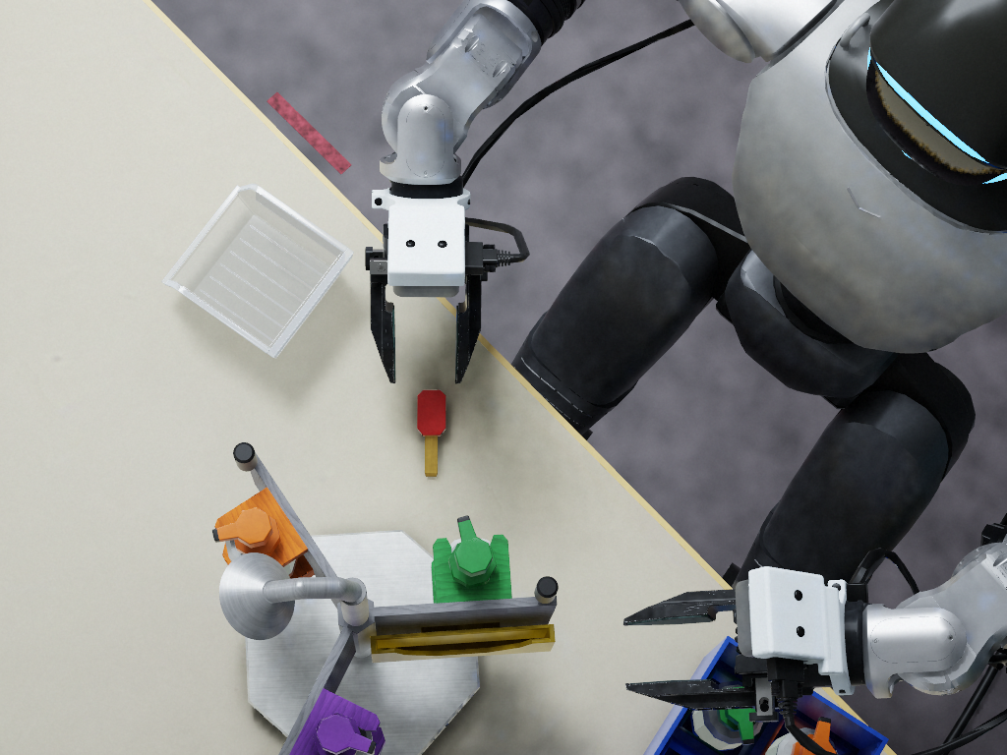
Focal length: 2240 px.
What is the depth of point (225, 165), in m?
1.61
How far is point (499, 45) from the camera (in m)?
1.44
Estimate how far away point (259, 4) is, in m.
2.48
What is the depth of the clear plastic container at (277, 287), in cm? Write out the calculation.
Physical span ≈ 9.3 cm
Edge pixels: (220, 321), (296, 212)
Apparent span = sqrt((296 - 220)^2 + (321 - 212)^2) = 133 px
Depth = focal length * physical span / apparent span = 2240 * 9.3 / 133 = 156.6 cm
